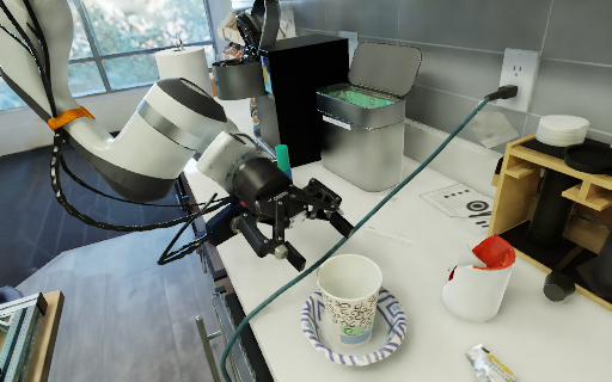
**Question:** Report the depth value at the foil packet located at (499, 371). Give it in millimetres. Number only.
**Answer:** 443

**Question:** Estimate the extra distance from the camera to the black coffeemaker located at (292, 123) compared with the point at (237, 238). Give it in millimetres. Number only.
**Answer:** 214

**Question:** Distance between the white mug located at (488, 287) and the grey bin located at (362, 116) please
Give it in millimetres. Number only.
**Answer:** 447

**Question:** am i right that the grey bin located at (362, 116) is further from camera than the white mug located at (488, 287)
**Answer:** yes

**Question:** What's the camera's distance to the paper cup located at (346, 273), in millimetres? Number only.
**Answer:** 528

**Question:** How far is the round black lid located at (569, 149) from where the picture was taken, in millimetres? Number only.
**Answer:** 544

